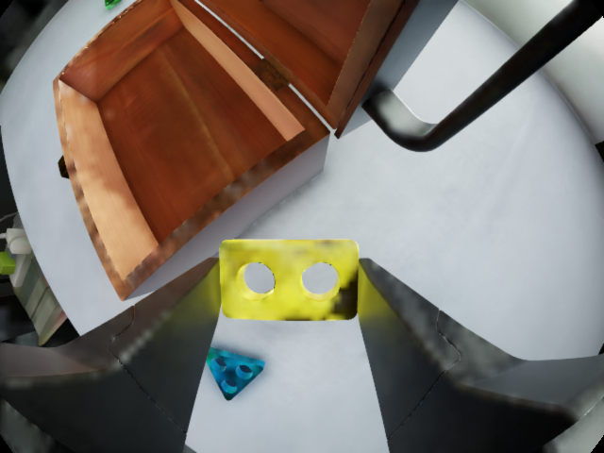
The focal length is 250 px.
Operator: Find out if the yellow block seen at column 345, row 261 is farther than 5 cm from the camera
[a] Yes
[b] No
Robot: [a]
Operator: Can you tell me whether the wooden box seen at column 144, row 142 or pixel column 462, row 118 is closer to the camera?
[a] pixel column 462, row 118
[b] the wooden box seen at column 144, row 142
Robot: [a]
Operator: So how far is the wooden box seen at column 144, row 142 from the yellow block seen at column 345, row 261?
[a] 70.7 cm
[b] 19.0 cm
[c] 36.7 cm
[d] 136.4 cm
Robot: [b]
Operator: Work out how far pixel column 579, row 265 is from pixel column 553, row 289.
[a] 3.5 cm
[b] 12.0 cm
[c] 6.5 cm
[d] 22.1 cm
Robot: [c]
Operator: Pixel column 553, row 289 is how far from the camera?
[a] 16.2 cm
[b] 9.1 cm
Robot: [a]
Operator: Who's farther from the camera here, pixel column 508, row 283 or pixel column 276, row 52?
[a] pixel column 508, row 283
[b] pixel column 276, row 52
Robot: [a]
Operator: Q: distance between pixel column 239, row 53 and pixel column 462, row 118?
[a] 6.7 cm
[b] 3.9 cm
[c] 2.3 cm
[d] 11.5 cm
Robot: [d]
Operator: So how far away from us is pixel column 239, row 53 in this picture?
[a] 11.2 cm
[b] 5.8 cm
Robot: [a]
